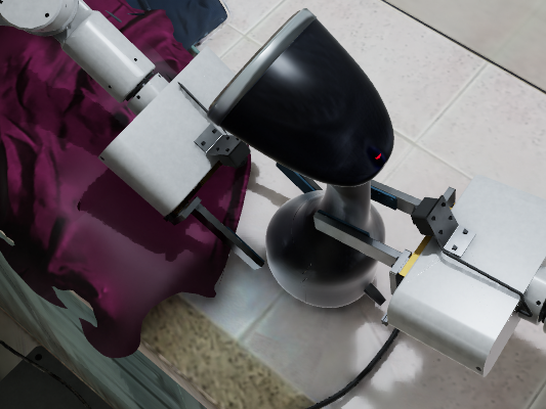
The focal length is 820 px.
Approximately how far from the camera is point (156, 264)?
829 millimetres

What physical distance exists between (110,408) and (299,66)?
3.134ft

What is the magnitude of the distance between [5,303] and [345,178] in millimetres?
1167

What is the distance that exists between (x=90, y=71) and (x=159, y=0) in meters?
0.255

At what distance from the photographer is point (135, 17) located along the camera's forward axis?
986mm

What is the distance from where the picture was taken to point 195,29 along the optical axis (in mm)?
1017

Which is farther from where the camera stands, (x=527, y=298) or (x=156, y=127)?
(x=156, y=127)

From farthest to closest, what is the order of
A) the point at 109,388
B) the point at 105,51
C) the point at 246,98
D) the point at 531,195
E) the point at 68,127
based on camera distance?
the point at 109,388 → the point at 68,127 → the point at 105,51 → the point at 531,195 → the point at 246,98

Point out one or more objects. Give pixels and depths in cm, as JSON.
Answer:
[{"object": "black cord", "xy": [383, 349], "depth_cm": 80.4}]

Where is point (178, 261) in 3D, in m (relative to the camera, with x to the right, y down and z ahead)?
(-0.096, 0.058, 0.837)

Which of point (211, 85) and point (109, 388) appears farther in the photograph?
point (109, 388)

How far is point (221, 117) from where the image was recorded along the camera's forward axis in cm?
61.6

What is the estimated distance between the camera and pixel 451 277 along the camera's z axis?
2.133ft

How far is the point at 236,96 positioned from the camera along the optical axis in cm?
61.2

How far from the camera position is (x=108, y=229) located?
2.738ft

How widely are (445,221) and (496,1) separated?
1.263 feet

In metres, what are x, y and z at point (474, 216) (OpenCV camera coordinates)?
(0.168, 0.010, 0.681)

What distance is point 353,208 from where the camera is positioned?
0.705m
